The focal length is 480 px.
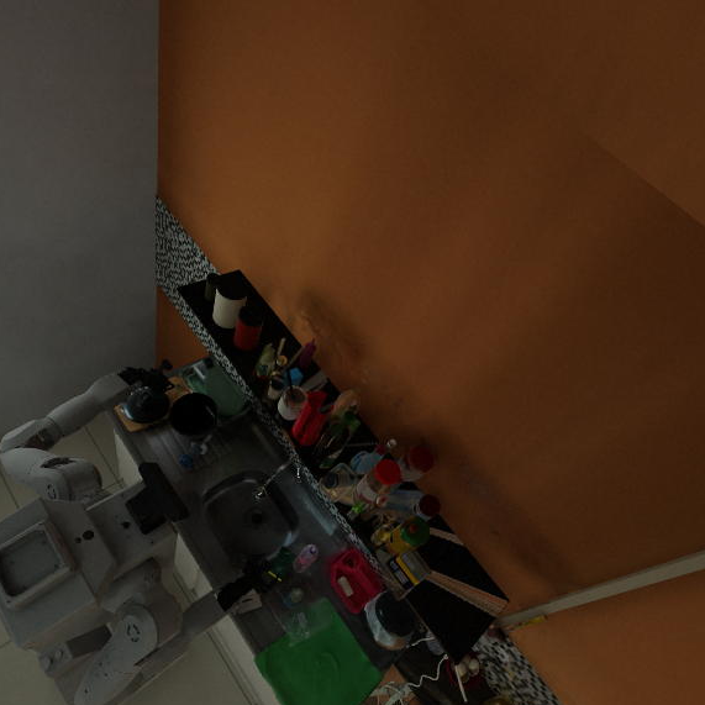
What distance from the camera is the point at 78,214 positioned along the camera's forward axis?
79.87 inches

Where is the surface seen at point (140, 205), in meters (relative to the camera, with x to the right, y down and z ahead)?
(-0.970, -0.661, 2.197)

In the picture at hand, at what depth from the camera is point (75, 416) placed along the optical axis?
64.95 inches

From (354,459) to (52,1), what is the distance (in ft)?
5.418

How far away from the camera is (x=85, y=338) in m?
2.592

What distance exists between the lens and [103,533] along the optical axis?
114.2 centimetres

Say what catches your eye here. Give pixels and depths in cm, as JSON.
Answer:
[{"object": "red-lidded jar", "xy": [385, 475], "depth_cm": 130.6}, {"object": "red soap tray", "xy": [351, 567], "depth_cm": 198.6}, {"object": "black cooking pot", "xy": [185, 419], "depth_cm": 214.5}, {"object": "yellow container", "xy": [399, 533], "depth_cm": 132.5}, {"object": "green cloth", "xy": [319, 672], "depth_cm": 171.6}, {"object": "white canister", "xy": [232, 284], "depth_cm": 162.2}]

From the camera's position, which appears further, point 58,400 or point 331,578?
point 58,400

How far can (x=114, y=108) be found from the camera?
1.813 metres

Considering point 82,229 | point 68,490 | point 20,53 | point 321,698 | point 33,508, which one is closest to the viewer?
point 33,508

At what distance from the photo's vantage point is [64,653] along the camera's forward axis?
66.65 inches

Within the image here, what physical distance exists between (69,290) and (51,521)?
5.129 ft

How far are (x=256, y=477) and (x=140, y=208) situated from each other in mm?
1342

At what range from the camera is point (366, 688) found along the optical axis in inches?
67.94

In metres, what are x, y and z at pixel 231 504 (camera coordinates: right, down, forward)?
(-0.545, 0.683, 2.091)

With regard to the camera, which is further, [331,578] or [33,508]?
[331,578]

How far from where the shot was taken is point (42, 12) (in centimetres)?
147.7

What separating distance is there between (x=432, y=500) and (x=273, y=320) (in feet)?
2.856
